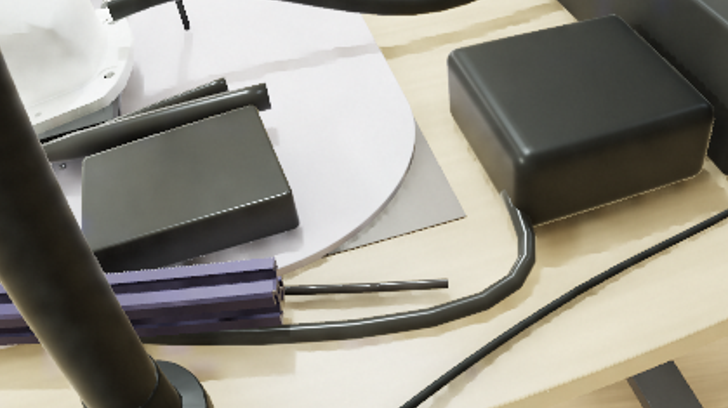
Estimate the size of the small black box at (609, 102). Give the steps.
Physical size ≈ 12.9 cm
Endpoints: (469, 145), (686, 79)
Size in pixels = √((686 - 469)² + (145 - 79)²) = 227 px
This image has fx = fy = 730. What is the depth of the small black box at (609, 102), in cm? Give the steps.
Depth = focal length · physical size / size in pixels = 730 · 12.9 / 227 = 41.5 cm
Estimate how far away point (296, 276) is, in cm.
37.0
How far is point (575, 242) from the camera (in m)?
0.38
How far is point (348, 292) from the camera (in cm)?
35.2
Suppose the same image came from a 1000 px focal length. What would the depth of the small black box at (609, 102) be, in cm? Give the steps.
Depth = focal length · physical size / size in pixels = 1000 · 12.9 / 227 = 56.8 cm
